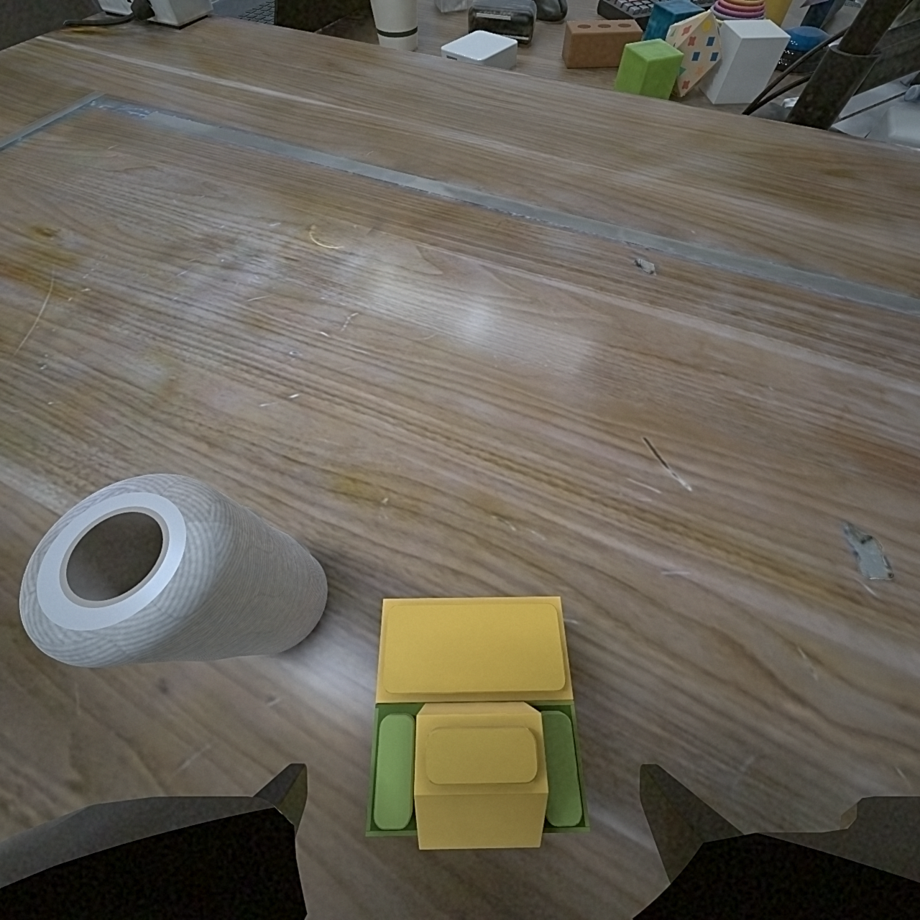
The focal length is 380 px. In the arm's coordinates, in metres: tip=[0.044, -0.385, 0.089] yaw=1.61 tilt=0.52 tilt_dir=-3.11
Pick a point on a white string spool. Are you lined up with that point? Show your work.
White string spool: pixel (241, 576)
Where the gripper would land: (471, 765)
Offset right in the picture: about -0.064 m
Offset up in the picture: about 0.049 m
Picture right, in the arm's axes = (cos(yaw), sin(yaw)) = (cos(1.61), sin(1.61)) = (-0.039, 0.999)
Picture up, in the arm's axes = (-sin(yaw), cos(yaw)) = (-0.999, -0.039)
Move = offset right * picture right + offset up * picture up = -0.064 * (-0.039, 0.999) + 0.049 * (-0.999, -0.039) = (-0.046, -0.066) m
New position = tip + move = (0.044, -0.385) + (-0.046, -0.066) = (-0.002, -0.451) m
Length of the move = sqrt((-0.046)^2 + (-0.066)^2) = 0.080 m
Lined up (within 0.02 m)? 0.080 >= 0.02, so no
